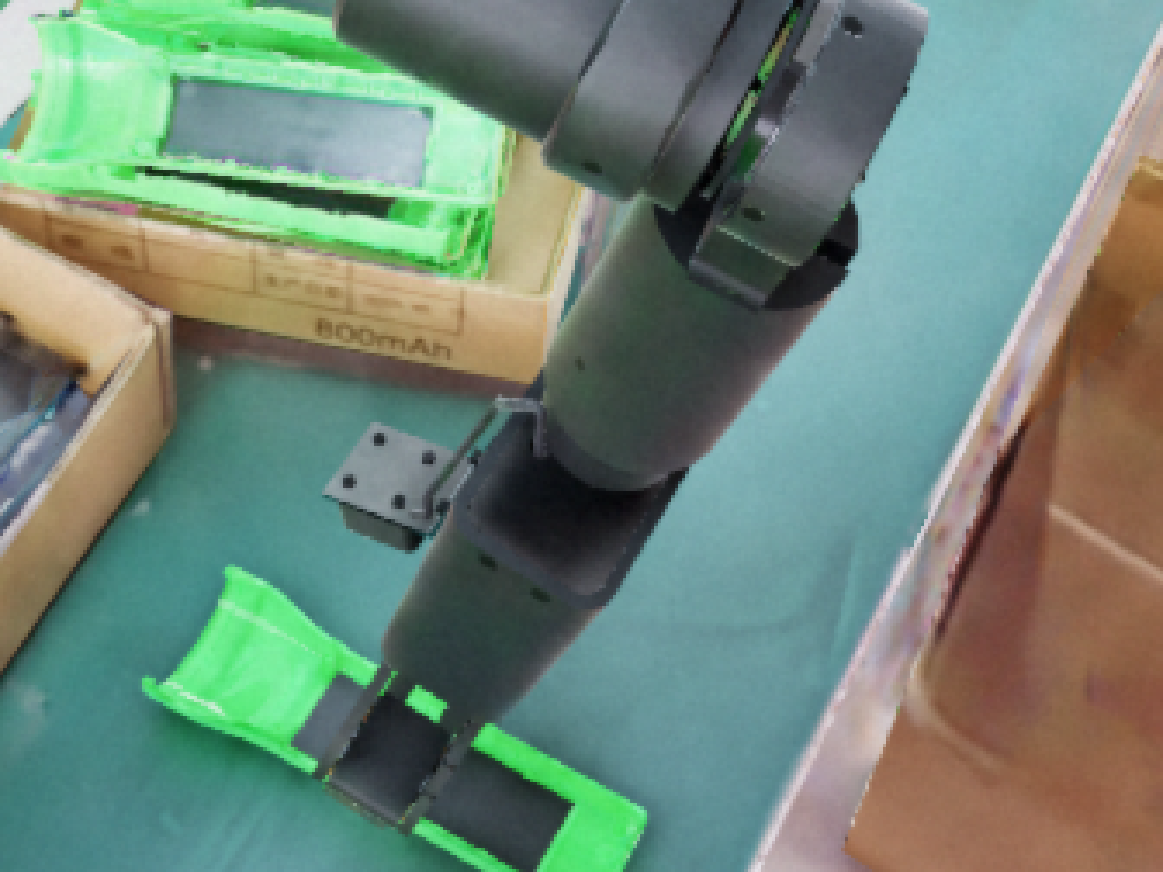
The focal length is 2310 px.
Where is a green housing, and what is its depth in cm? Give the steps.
Pixel: (240, 648)
Endpoints: (225, 730), (300, 610)
Size in pixels = √((300 − 225)² + (730 − 610)²) = 142 px
Actual size ≈ 4.9 cm
Depth = focal length × actual size ÷ size in pixels = 2310 × 4.9 ÷ 142 = 79.7 cm
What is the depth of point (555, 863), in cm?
77.1
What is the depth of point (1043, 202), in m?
0.981
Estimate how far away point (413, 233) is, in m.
0.810
